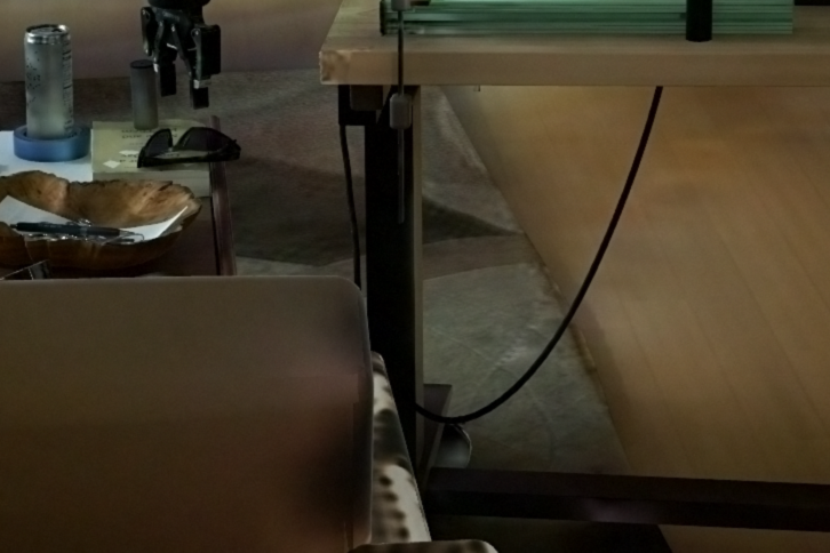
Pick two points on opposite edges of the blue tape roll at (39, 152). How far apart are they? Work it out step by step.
Real size: about 9.4 cm
Edge pixels: (13, 144), (91, 141)
Size in the image = sqrt((91 - 13)^2 + (144 - 141)^2) = 78 px
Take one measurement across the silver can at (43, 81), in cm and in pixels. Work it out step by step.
Real size: about 5.6 cm
Edge pixels: (25, 82), (71, 81)
Size in the image = sqrt((71 - 25)^2 + (82 - 81)^2) = 46 px
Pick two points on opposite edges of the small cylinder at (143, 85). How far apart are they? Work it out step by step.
Real size: about 8.6 cm
Edge pixels: (142, 59), (146, 130)
Size in the image = sqrt((146 - 142)^2 + (130 - 59)^2) = 71 px
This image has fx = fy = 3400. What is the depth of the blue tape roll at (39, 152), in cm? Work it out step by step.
Depth = focal length * real size / size in the image = 3400 * 9.4 / 78 = 409.7 cm
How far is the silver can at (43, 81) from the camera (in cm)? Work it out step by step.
Depth = focal length * real size / size in the image = 3400 * 5.6 / 46 = 413.9 cm
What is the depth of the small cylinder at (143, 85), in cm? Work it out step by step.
Depth = focal length * real size / size in the image = 3400 * 8.6 / 71 = 411.8 cm
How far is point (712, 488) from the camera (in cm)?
389.9
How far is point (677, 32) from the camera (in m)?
3.49
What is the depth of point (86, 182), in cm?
388.5
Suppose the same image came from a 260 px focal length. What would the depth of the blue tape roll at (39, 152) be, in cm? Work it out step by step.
Depth = focal length * real size / size in the image = 260 * 9.4 / 78 = 31.3 cm
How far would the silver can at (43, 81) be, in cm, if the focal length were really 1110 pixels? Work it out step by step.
Depth = focal length * real size / size in the image = 1110 * 5.6 / 46 = 135.1 cm
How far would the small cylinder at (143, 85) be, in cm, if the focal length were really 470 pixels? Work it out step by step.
Depth = focal length * real size / size in the image = 470 * 8.6 / 71 = 56.9 cm
